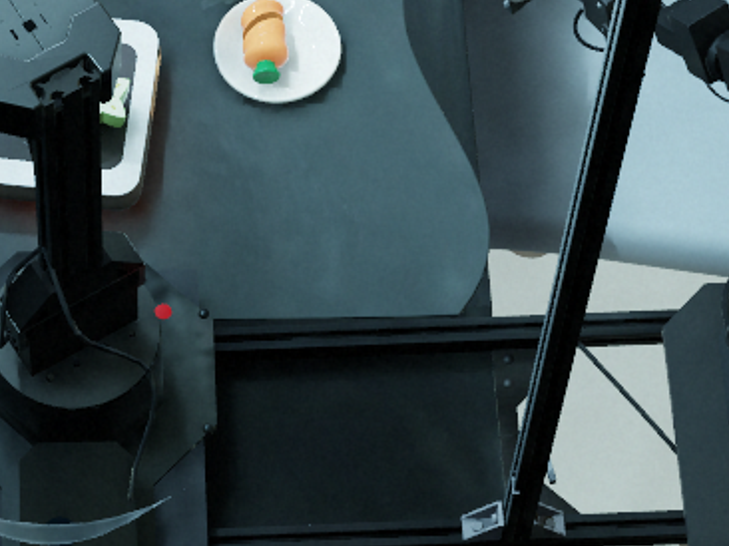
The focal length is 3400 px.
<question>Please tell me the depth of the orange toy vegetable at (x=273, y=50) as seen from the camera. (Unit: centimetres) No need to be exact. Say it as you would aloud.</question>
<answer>Two hundred sixty-two centimetres</answer>
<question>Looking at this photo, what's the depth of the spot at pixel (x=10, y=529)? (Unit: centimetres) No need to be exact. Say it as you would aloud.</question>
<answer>Two hundred nineteen centimetres</answer>
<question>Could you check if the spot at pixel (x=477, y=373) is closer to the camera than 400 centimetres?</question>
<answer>Yep</answer>
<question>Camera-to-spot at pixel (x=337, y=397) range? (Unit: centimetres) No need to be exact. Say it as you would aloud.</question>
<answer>Two hundred fifty-three centimetres</answer>
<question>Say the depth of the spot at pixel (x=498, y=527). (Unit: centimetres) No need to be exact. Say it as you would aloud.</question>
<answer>Two hundred forty-four centimetres</answer>
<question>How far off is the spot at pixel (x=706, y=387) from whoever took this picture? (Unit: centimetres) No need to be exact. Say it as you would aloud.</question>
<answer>Two hundred fifty-two centimetres</answer>
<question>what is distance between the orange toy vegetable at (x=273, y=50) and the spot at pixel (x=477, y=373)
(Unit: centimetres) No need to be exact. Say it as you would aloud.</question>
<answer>Thirty centimetres</answer>
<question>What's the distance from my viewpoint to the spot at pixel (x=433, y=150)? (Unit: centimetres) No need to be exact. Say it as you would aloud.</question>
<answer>Two hundred sixty-three centimetres</answer>
